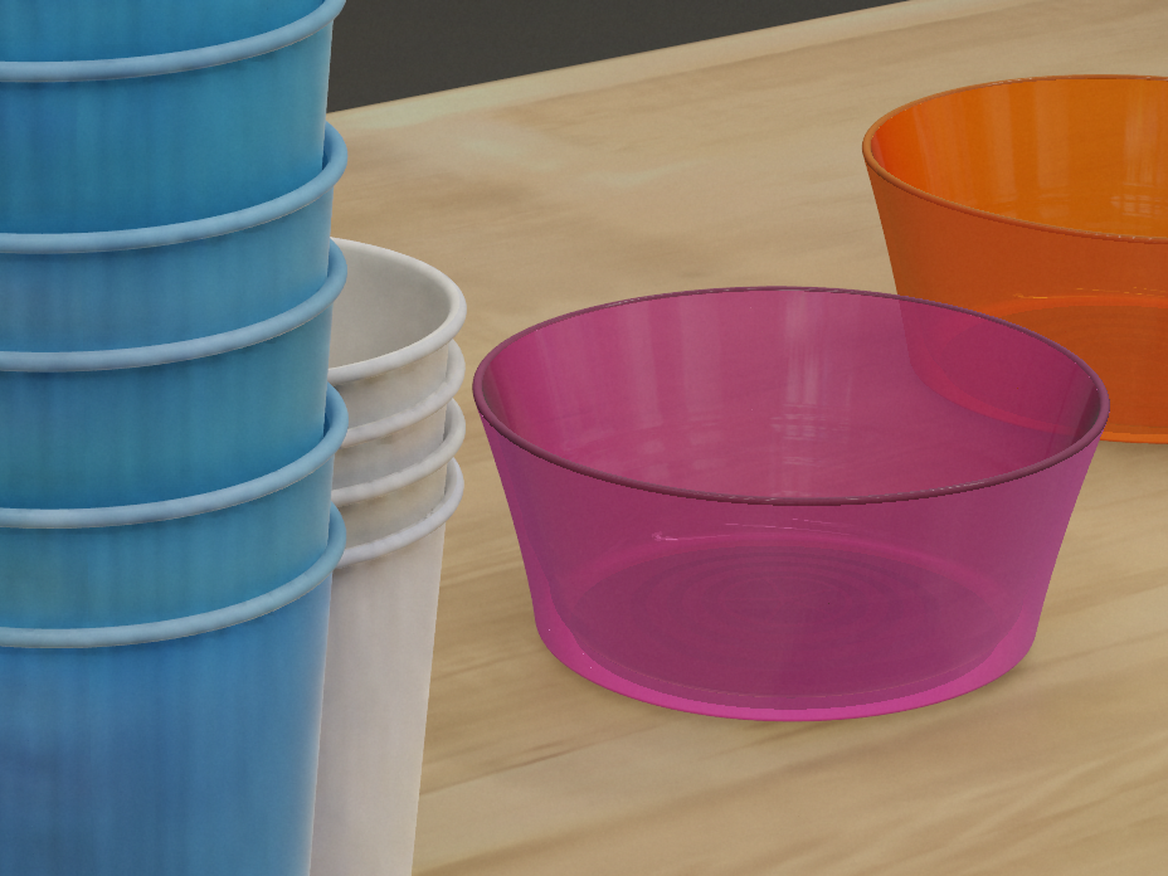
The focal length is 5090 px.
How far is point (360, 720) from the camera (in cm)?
78.1
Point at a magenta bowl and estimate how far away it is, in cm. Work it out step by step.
Pixel: (884, 538)
Opposite edges: (508, 503), (1074, 503)
Size in pixels = 1074 - 508 = 566 px
Real size ≈ 10.3 cm
Distance = focal length · real size / size in pixels = 5090 · 10.3 / 566 = 92.6 cm
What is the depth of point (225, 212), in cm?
65.4
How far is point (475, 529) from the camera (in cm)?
102.3
